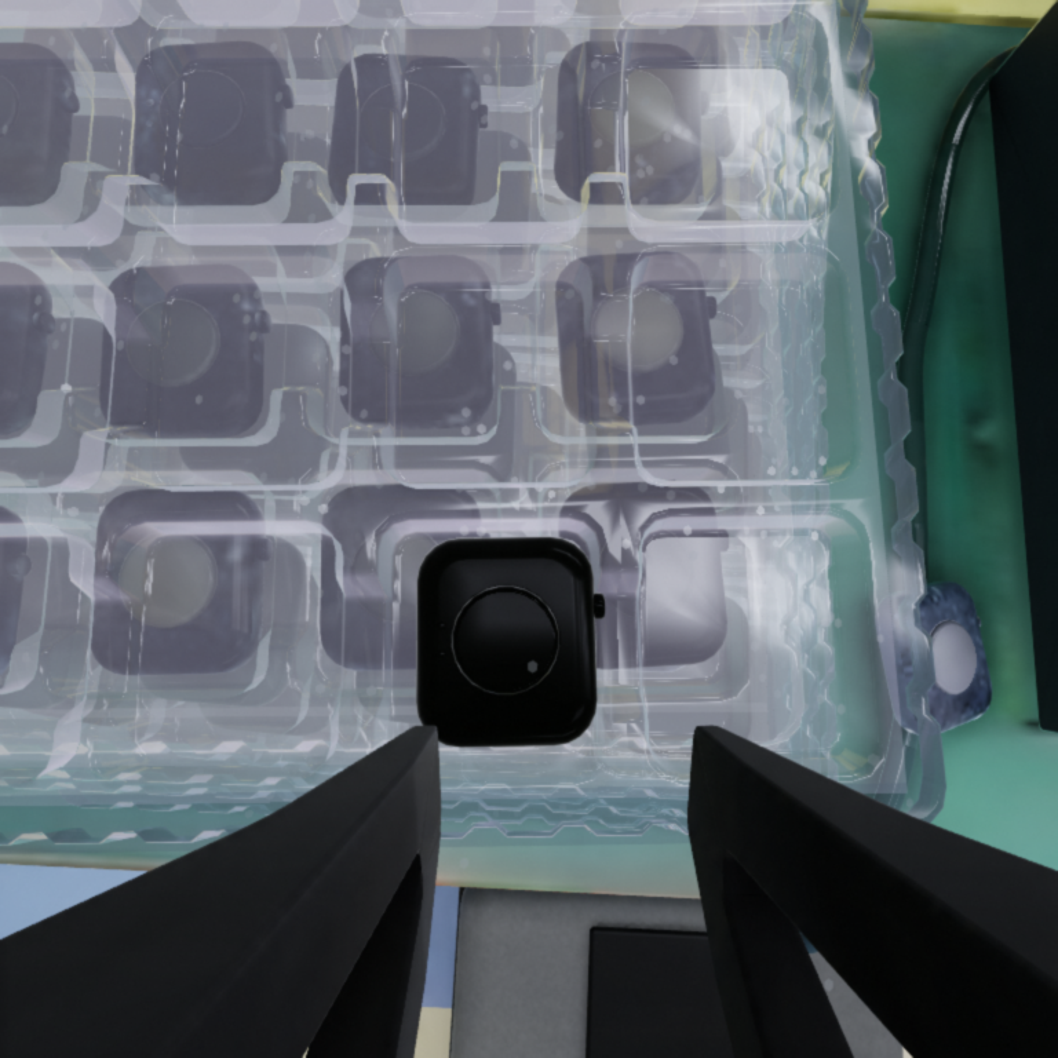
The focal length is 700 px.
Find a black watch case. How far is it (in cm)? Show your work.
Location: (499, 626)
Endpoints: (510, 537), (510, 746)
Apparent span = 746 − 537 = 209 px
Actual span ≈ 4.4 cm
Distance from the camera = focal length × actual span / apparent span = 700 × 4.4 / 209 = 14.7 cm
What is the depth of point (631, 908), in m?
0.73
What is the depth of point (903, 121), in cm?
26.7
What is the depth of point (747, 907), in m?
0.07
